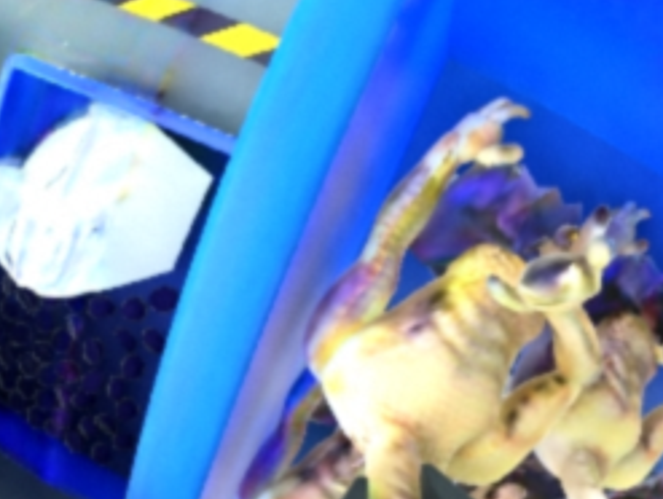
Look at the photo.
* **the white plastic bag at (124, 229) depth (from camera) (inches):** 24.1
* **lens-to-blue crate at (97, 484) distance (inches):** 28.7
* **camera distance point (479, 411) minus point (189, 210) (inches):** -19.2
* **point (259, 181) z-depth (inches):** 3.8
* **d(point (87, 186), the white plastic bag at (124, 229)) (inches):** 3.2
